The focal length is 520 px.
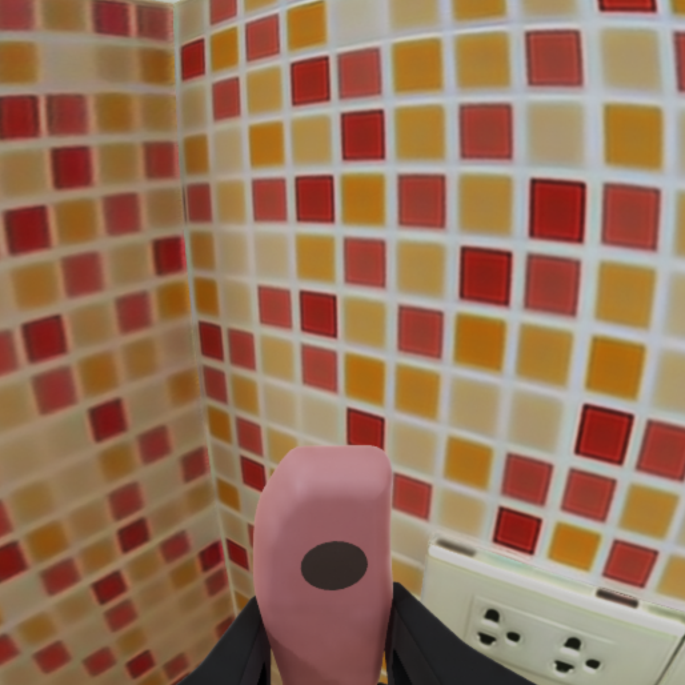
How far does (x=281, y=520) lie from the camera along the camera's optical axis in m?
0.08

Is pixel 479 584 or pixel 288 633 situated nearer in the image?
pixel 288 633

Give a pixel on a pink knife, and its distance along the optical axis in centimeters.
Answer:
[340, 565], 8.0 centimeters

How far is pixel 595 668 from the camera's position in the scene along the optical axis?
17.5 centimetres

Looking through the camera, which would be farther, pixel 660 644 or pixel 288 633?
pixel 660 644

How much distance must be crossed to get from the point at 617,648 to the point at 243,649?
0.18 meters

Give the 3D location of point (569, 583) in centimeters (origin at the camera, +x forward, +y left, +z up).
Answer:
(18.1, -9.4, -9.6)

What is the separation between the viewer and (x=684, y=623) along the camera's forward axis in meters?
0.15

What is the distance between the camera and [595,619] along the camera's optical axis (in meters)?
0.17

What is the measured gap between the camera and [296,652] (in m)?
0.09

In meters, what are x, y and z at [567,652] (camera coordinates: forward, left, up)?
(0.182, -0.099, -0.131)

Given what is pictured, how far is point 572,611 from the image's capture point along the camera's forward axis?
0.580 feet

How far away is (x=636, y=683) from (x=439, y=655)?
0.18 metres

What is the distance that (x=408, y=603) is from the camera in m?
0.09

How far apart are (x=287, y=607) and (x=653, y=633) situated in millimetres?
166

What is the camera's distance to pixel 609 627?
0.550 ft

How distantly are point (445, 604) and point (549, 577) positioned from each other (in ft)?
0.18
